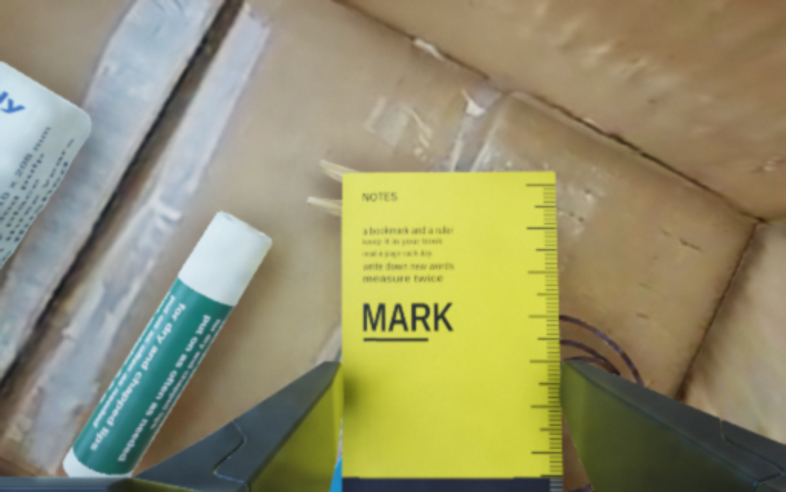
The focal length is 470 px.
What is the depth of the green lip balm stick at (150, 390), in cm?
11.4
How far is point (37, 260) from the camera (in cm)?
13.5
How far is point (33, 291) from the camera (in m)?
0.134
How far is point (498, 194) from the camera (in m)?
0.110
